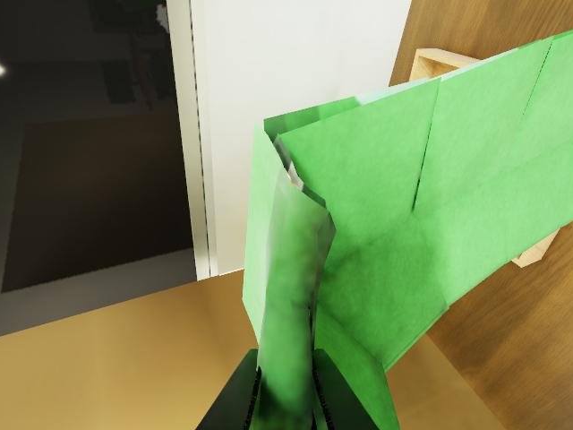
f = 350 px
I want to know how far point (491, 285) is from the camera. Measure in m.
0.559
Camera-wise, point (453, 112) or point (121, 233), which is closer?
point (453, 112)
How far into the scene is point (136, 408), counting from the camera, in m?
0.571
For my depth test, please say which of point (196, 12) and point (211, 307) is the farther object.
point (211, 307)
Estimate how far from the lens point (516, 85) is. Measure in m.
0.170
